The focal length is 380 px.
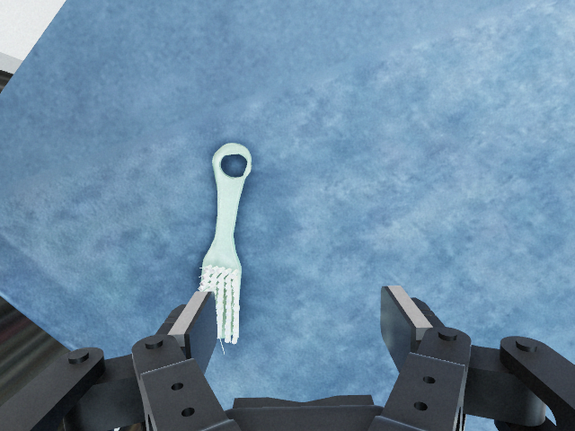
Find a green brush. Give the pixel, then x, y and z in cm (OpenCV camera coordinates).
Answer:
[225, 277], at (-4.9, 5.0, 30.5)

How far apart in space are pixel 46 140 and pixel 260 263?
191 millimetres

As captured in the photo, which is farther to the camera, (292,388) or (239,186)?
(292,388)

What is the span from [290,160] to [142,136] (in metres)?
0.12

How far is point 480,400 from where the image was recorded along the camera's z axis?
0.10m

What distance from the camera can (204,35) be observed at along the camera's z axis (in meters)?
0.28

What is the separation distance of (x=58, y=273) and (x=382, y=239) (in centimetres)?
26.6

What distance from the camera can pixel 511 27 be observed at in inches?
10.89

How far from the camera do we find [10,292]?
0.32 meters

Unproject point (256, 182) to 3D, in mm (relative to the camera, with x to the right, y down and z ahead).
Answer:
(-24, -26, 299)

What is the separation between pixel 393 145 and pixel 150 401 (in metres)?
0.26

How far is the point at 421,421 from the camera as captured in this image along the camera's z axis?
0.07m

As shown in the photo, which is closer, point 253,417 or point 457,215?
point 253,417

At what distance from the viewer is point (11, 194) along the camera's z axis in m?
0.30

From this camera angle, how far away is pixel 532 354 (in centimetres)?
9.6

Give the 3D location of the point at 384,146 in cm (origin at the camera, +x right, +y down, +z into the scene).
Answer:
(7.4, -5.3, 29.3)

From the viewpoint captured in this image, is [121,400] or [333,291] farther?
[333,291]

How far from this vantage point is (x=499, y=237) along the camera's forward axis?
30.5cm
